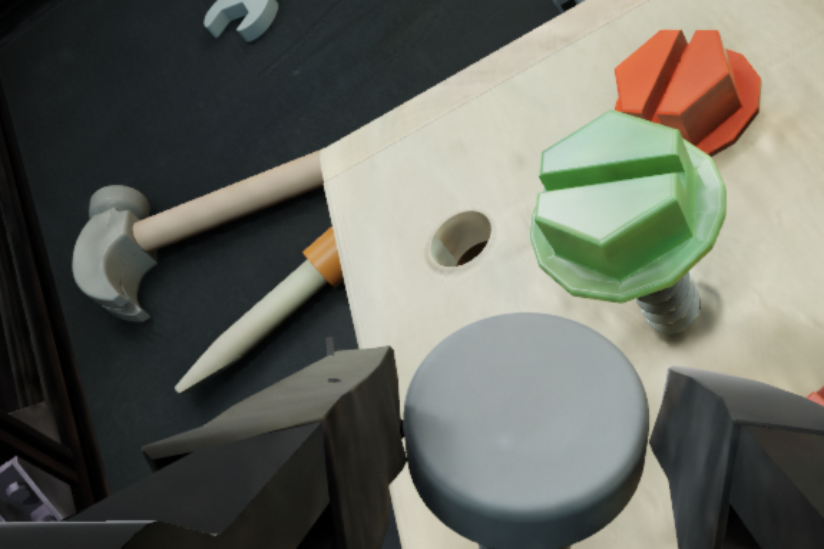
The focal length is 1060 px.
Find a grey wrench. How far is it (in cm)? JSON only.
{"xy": [225, 10], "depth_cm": 58.8}
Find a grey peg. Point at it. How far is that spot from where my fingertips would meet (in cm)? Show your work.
Where the fingertips would meet: at (527, 378), depth ≈ 14.2 cm
Grey peg: at (508, 429), depth ≈ 13.5 cm
Forward = object depth - fingertip depth = 13.5 - 14.2 = -0.7 cm
Right of the fingertips ≈ -0.3 cm
Down from the fingertips ≈ 0.6 cm
Total distance = √(forward² + right² + down²) = √((-0.7)² + (-0.3)² + 0.6²) = 1.0 cm
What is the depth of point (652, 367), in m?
0.202
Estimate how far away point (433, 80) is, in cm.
48.9
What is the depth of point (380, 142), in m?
0.273
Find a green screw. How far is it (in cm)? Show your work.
Position in the image: (671, 207)
Opposite edges: (537, 193), (715, 243)
Apparent size = √((715 - 537)² + (243 - 193)²) = 185 px
Physical size ≈ 3.0 cm
Distance from the camera = focal length × physical size / apparent size = 1060 × 3.0 / 185 = 17.2 cm
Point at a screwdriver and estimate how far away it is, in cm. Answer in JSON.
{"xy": [328, 268], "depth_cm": 42.8}
